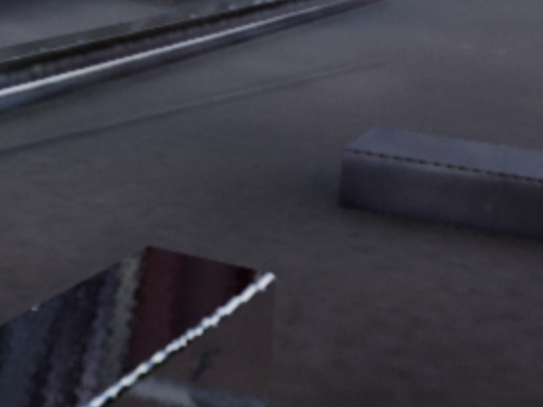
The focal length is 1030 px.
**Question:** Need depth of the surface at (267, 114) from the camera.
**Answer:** The surface at (267, 114) sits about 917 millimetres away.

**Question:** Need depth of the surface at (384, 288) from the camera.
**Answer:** The surface at (384, 288) sits about 543 millimetres away.

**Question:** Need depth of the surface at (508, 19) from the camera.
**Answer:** The surface at (508, 19) sits about 1677 millimetres away.

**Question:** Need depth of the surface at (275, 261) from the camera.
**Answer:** The surface at (275, 261) sits about 573 millimetres away.

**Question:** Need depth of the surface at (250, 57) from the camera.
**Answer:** The surface at (250, 57) sits about 1185 millimetres away.

